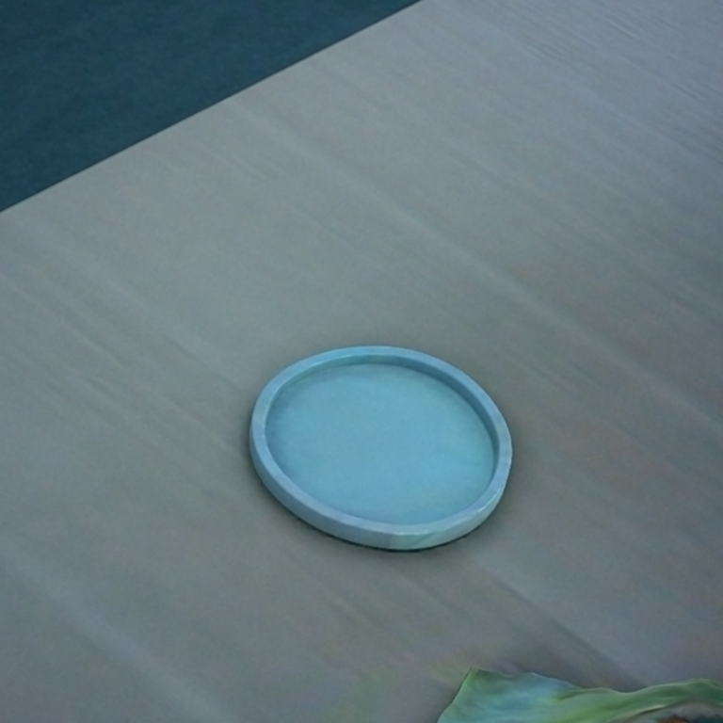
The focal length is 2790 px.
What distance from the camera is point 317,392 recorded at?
29.47 inches

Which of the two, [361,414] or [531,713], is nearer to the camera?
[531,713]

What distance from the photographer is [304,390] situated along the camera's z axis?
29.47 inches

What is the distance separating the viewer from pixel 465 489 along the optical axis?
72.7 centimetres

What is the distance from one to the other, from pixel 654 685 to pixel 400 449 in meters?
0.11

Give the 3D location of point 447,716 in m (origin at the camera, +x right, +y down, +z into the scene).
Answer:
(0.020, 0.084, 0.660)

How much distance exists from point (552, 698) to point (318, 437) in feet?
0.36

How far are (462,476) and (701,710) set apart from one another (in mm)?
118

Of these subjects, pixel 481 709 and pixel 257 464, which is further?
pixel 257 464

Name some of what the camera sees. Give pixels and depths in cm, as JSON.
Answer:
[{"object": "round lid", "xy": [349, 450], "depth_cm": 73.3}]

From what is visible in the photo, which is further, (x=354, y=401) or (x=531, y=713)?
(x=354, y=401)

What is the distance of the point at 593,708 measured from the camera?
0.65 meters

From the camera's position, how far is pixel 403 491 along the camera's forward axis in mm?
723

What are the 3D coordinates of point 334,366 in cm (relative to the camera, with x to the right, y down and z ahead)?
(-0.7, 0.1, 75.6)

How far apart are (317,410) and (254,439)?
0.03m

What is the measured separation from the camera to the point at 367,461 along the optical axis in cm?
73.0

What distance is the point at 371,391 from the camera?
0.75 metres

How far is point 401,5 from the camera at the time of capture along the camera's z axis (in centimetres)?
217.7
